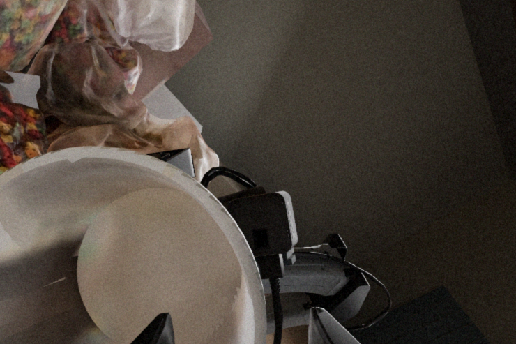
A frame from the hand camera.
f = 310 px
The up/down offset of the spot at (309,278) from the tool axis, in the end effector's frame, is 19 centimeters down.
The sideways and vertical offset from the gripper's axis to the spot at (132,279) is 5 centimeters left and 3 centimeters down.
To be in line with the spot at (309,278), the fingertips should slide 10 centimeters right.
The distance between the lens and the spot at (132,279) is 17 centimeters.
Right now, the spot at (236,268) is 7 centimeters from the gripper tips.
